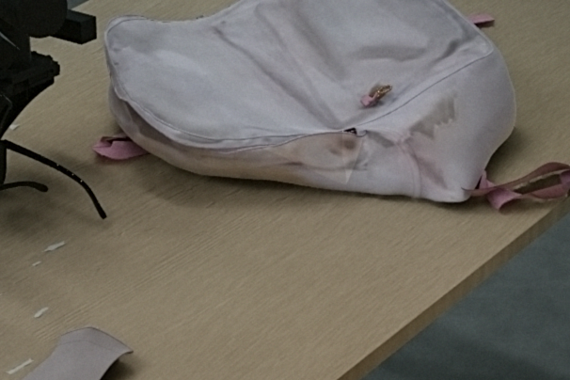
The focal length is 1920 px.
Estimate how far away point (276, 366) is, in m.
1.786
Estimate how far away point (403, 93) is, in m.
2.090
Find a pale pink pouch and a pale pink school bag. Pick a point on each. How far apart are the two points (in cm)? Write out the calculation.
Pale pink pouch: pixel (81, 367), depth ≈ 175.9 cm
Pale pink school bag: pixel (354, 68), depth ≈ 213.2 cm
Gap across the image ≈ 42.3 cm
Depth gap = 213.2 − 175.9 = 37.3 cm
Distance = √(gap across the image² + depth gap²) = √(42.3² + 37.3²) = 56.4 cm
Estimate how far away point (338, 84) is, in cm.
212.8
